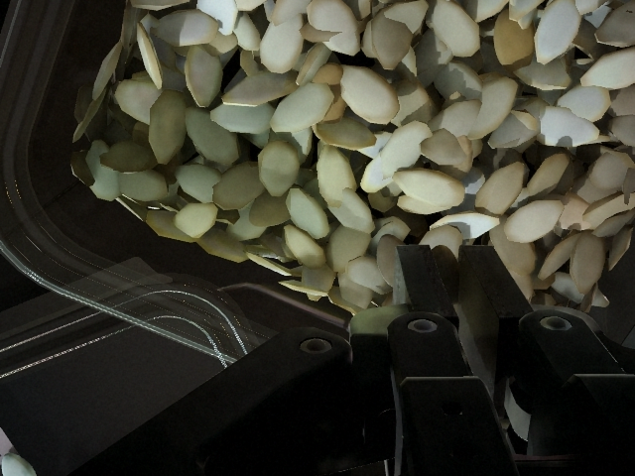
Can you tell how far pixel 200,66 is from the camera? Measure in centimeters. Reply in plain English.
Maybe 19.3 centimeters.
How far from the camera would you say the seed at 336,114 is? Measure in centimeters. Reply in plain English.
Somewhere near 19.5 centimeters.
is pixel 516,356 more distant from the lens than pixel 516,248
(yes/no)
no
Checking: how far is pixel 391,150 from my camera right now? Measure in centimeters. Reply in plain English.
Estimated at 19.5 centimeters.
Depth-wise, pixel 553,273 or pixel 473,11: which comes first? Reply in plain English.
Pixel 473,11 is the nearer one.
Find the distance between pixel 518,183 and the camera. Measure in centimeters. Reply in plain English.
Estimated at 19.8 centimeters.
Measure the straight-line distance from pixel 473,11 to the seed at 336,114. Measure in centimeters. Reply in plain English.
Around 4.3 centimeters, point to point.
